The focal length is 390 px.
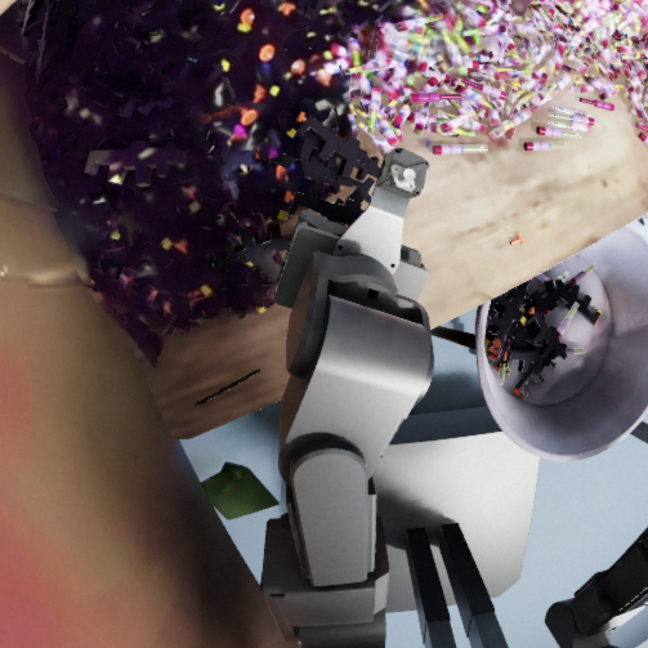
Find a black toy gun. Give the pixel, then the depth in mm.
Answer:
(347, 208), 353 mm

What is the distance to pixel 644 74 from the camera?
34.0 cm

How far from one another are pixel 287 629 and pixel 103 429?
26.3 centimetres

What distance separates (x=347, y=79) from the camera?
0.35m

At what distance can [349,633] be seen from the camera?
0.976 feet

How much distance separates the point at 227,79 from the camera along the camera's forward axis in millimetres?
302

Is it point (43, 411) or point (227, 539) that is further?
point (227, 539)

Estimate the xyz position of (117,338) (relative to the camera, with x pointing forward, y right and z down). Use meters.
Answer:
(0.415, -0.242, 0.018)

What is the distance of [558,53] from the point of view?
34.5cm

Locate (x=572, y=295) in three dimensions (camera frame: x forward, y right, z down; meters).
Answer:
(0.527, 0.390, -0.042)

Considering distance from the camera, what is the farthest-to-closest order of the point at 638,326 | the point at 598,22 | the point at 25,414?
the point at 638,326 > the point at 598,22 > the point at 25,414

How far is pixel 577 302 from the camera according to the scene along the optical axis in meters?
0.53

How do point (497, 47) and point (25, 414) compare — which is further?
point (497, 47)

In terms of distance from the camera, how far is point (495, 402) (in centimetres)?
45.1

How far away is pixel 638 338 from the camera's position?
0.48 metres

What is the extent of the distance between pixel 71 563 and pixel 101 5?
522mm

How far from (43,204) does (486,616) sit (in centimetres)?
97.0

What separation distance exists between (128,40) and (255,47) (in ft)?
0.45
